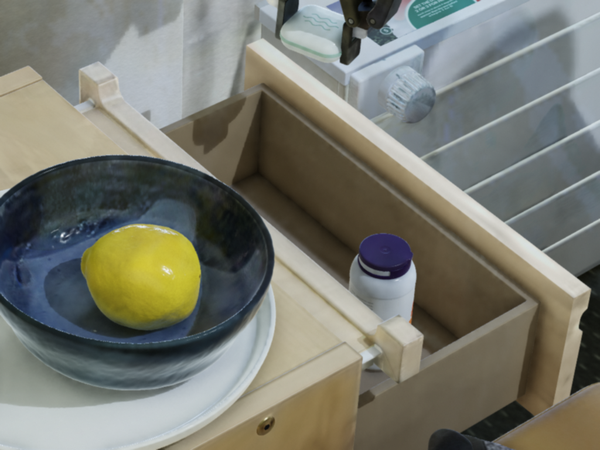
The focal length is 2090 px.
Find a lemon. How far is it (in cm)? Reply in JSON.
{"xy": [147, 287], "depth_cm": 132.1}
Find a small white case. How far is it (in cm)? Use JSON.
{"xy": [321, 25], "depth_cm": 160.0}
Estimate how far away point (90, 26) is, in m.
1.76
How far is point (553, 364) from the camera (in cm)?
157.3
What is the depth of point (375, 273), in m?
1.55
